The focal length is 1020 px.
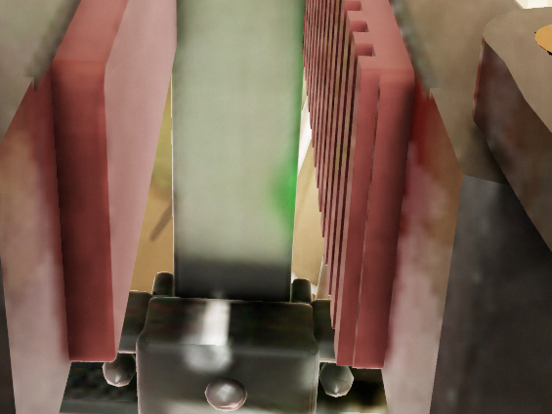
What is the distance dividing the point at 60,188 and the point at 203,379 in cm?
7.6

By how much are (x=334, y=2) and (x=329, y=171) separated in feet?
0.04

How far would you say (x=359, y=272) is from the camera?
2.56 inches

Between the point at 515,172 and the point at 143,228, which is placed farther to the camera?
the point at 143,228

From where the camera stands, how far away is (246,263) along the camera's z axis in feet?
0.45

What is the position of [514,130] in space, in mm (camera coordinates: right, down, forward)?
(10, -3, 42)

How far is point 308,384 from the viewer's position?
5.26 inches

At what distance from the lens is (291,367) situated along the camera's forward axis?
13.2 centimetres

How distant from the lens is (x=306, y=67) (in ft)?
0.36

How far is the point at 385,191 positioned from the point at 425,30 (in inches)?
0.40

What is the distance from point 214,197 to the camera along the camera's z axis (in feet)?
0.43

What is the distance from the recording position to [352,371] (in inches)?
5.60

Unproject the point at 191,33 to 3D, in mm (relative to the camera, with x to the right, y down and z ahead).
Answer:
(-10, -20, 118)

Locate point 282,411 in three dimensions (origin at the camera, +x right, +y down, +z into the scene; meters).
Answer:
(0.001, 0.027, 0.136)

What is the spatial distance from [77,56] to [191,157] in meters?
0.07

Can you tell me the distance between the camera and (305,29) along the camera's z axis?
0.11m

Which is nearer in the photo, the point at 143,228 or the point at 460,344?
the point at 460,344

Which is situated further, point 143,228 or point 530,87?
point 143,228

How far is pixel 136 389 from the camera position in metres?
0.14
